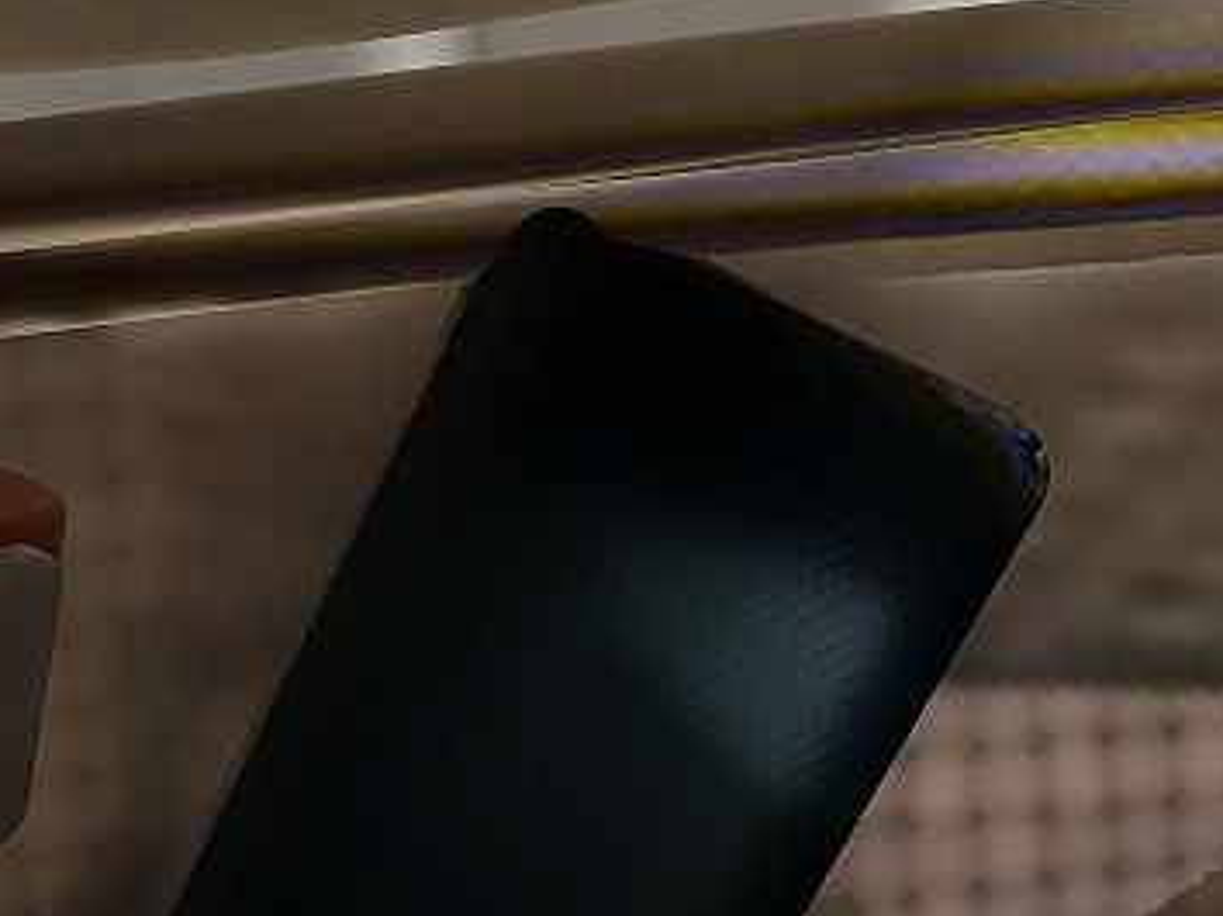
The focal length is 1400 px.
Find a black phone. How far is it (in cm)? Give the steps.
Pixel: (741, 644)
Endpoints: (297, 627), (822, 881)
Span in pixels = √((822 − 297)² + (881 − 627)²) = 583 px
True span ≈ 6.5 cm
Distance from the camera = focal length × true span ÷ span in pixels = 1400 × 6.5 ÷ 583 = 15.6 cm
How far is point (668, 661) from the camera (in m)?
0.149
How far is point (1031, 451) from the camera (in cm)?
14.5
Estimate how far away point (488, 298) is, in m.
0.142
